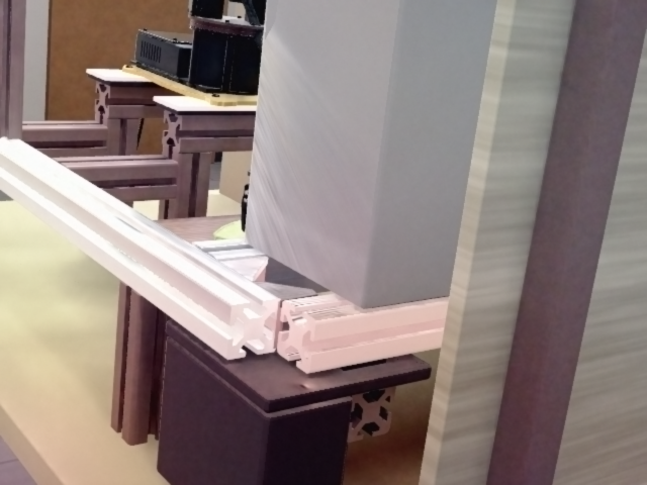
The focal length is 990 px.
In this image, the depth of the point at (x=347, y=439) is roughly 26.2 inches.
Out of the point at (x=248, y=134) and the point at (x=554, y=438), closest to the camera is the point at (x=554, y=438).
Ranking the point at (x=458, y=388) and the point at (x=414, y=205) by depth, the farther comes out as the point at (x=414, y=205).
Measured from the camera, the point at (x=594, y=311) is 16.7 inches away.
